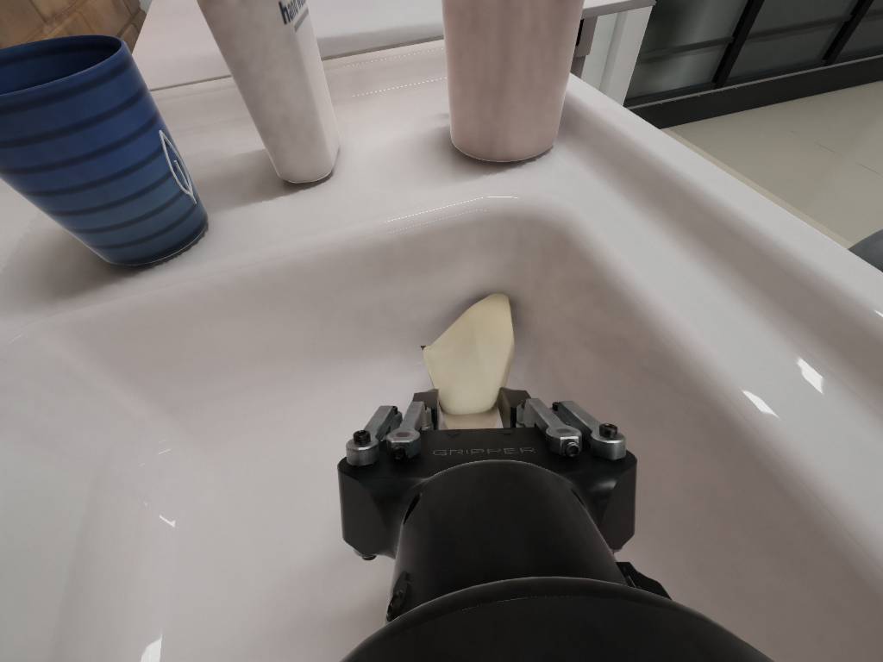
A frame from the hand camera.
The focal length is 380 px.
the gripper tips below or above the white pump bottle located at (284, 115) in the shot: below
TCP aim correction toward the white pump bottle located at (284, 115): 0.11 meters left; 0.16 meters up
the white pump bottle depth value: 0.22 meters
